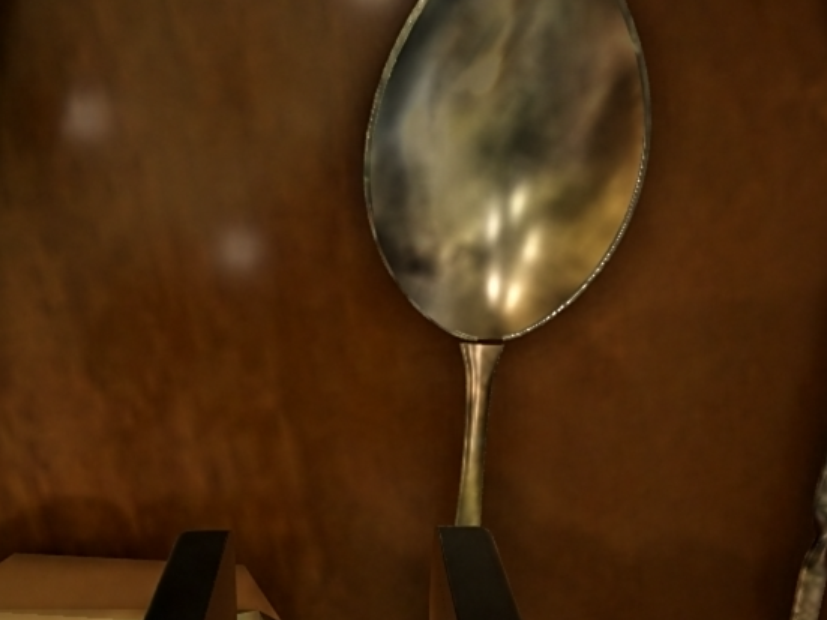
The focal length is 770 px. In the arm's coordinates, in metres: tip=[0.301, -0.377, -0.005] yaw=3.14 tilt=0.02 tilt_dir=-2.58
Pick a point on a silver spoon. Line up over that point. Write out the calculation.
Silver spoon: at (514, 122)
Spot straight below the gripper: (333, 432)
Gap right in the picture ≈ 0.030 m
Gap up in the picture ≈ 0.057 m
Picture right, in the arm's axes = (cos(yaw), sin(yaw)) = (cos(3.14), sin(3.14)) = (-1.000, 0.002)
Picture up, in the arm's axes = (-sin(yaw), cos(yaw)) = (-0.002, -1.000)
Move = gap right × picture right + gap up × picture up = 0.030 × (-1.000, 0.002) + 0.057 × (-0.002, -1.000) = (-0.030, -0.057) m
Goal = tip + move = (0.301, -0.377) + (-0.030, -0.057) = (0.271, -0.434) m
Distance to move = √((-0.030)² + (-0.057)²) = 0.064 m
Lined up before the move (within 0.02 m)? 0.064 ≥ 0.02, so no
